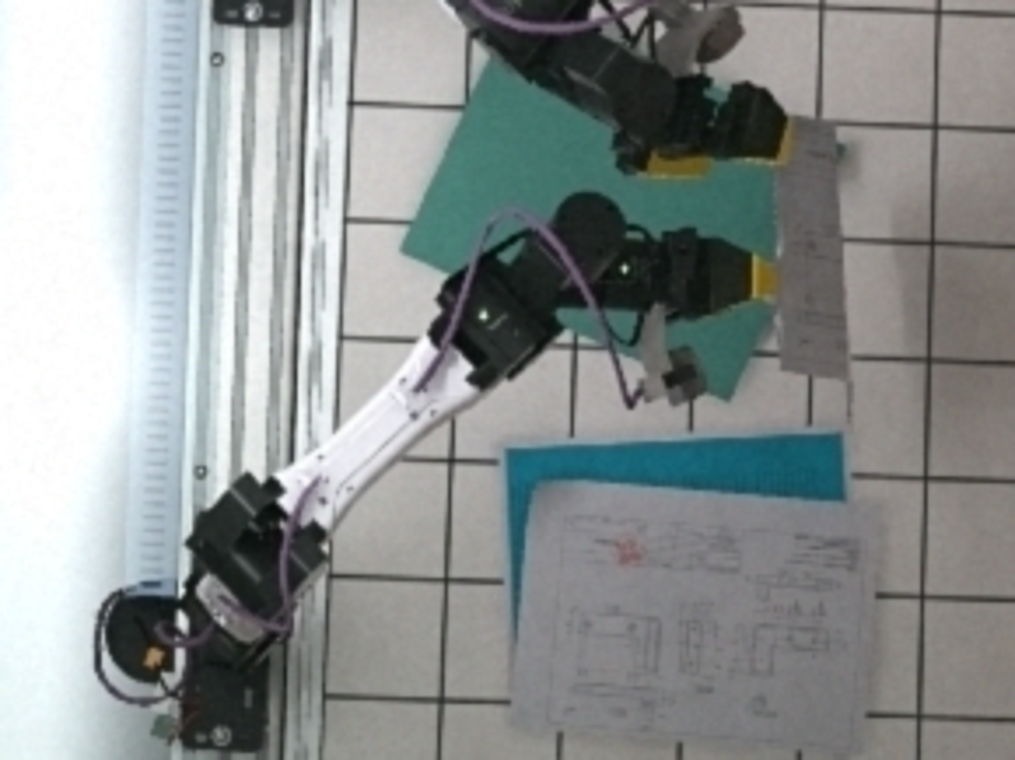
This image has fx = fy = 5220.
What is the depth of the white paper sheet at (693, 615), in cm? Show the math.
Real size ≈ 29.4 cm
Endpoints: (522, 601), (870, 630)
Apparent size = sqrt((870 - 522)^2 + (630 - 601)^2) = 349 px
Depth = focal length * real size / apparent size = 5220 * 29.4 / 349 = 439.7 cm
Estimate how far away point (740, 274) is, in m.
4.051
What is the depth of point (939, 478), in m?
4.418
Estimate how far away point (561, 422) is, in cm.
440.6
